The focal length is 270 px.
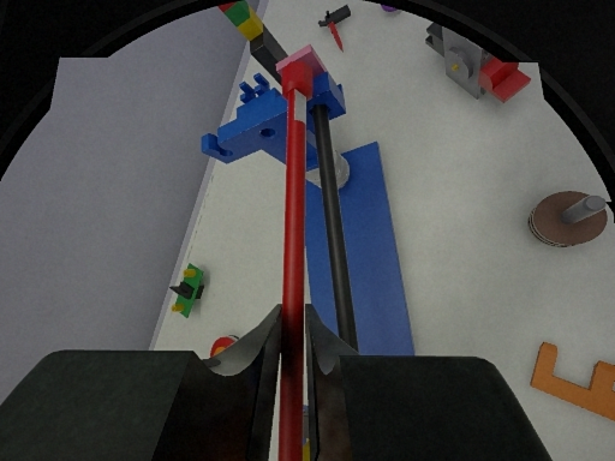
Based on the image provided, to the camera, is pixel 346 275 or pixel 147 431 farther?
pixel 346 275

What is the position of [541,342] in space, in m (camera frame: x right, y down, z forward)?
(0.214, 0.103, 0.246)

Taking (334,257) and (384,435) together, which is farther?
(334,257)

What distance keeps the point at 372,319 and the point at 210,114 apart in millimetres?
496

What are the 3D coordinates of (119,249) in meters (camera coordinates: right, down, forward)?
(-0.336, 0.033, 0.479)

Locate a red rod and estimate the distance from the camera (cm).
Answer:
(296, 238), 14.7 cm

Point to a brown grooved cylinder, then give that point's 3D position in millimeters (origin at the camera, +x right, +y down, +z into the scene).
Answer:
(587, 211), at (193, -13, 184)

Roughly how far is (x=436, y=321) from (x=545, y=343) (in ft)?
0.293

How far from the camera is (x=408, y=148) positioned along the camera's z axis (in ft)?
1.090

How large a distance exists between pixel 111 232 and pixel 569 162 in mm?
625

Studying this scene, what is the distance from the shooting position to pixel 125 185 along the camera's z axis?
1.502 ft

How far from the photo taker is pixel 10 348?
1.298 ft

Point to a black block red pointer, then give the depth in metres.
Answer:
(334,19), 0.401 metres

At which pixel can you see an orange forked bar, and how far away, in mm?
(599, 400), 219 mm

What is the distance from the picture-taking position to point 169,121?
0.487 m

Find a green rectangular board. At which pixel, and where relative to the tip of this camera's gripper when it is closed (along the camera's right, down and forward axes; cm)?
(192,274), offset (-18.5, 3.5, 30.7)

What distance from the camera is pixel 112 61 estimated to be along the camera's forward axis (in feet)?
1.301

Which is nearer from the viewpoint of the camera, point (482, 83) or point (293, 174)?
point (293, 174)

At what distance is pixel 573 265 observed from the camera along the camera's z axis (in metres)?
0.243

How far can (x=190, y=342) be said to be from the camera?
0.472 metres

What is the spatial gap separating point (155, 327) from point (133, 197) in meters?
0.292

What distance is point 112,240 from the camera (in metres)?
0.466
